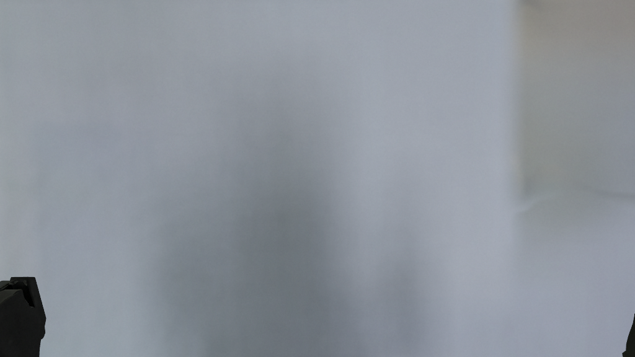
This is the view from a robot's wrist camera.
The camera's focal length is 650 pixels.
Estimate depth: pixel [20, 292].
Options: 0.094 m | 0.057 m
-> 0.094 m
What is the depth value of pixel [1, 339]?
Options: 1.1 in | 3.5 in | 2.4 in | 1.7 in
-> 3.5 in
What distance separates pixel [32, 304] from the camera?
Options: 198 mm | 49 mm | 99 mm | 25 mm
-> 99 mm
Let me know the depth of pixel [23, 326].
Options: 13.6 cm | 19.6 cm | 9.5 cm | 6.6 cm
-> 9.5 cm
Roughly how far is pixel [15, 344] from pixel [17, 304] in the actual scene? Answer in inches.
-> 0.2 in.
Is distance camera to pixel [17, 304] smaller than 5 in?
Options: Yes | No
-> Yes
